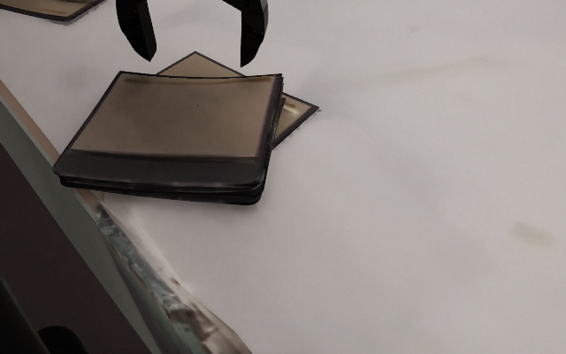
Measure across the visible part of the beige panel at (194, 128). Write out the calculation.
Physical size ≈ 18.6 cm
Edges: (80, 127), (270, 130)
Apparent size = √((270 − 80)² + (130 − 127)²) = 190 px
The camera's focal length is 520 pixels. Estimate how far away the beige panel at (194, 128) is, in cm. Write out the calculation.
Depth = focal length × physical size / apparent size = 520 × 18.6 / 190 = 50.9 cm
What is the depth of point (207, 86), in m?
0.547
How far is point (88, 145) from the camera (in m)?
0.487
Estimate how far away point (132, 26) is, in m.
0.529
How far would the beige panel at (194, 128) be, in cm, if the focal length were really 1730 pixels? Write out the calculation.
Depth = focal length × physical size / apparent size = 1730 × 18.6 / 190 = 169.4 cm
